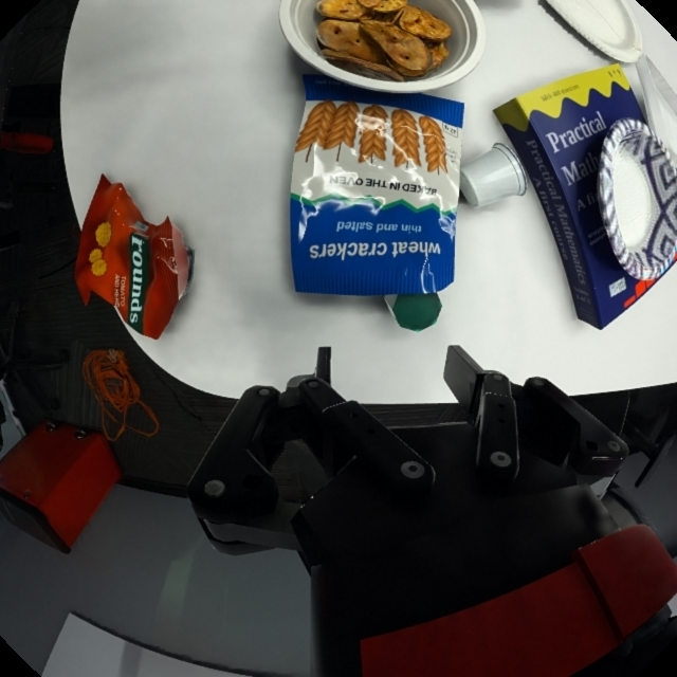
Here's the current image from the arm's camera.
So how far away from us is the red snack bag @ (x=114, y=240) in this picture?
8.5in.

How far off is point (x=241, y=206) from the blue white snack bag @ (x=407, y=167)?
5.5in.

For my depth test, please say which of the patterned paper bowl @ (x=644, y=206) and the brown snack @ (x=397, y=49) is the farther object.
The patterned paper bowl.

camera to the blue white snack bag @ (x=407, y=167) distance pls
8.1in.

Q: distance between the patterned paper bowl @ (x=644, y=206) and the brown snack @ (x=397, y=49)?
11.3in.

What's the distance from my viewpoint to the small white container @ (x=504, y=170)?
7.5in.

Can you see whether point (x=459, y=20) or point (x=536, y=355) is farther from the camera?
Point (x=536, y=355).

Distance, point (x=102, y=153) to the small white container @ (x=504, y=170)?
14.6in.

